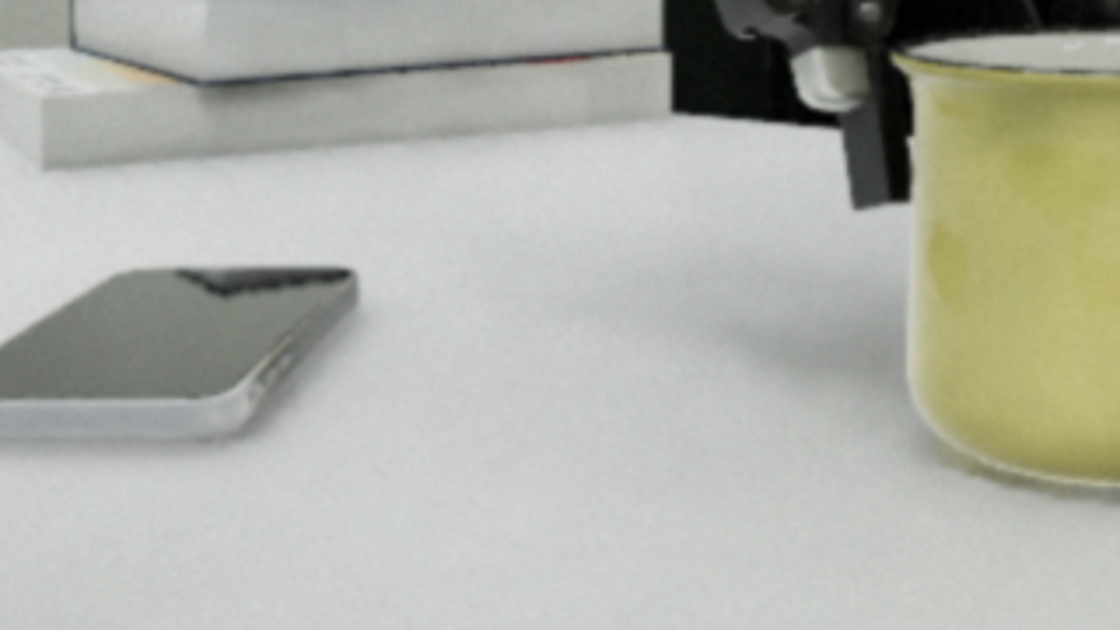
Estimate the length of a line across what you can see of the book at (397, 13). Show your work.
Physical span ≈ 29.7 cm
Opposite edges: (70, 28), (661, 2)
Apparent span = √((661 − 70)² + (28 − 2)²) = 592 px
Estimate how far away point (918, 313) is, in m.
0.424
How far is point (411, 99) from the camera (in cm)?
89.8
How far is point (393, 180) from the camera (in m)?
0.796
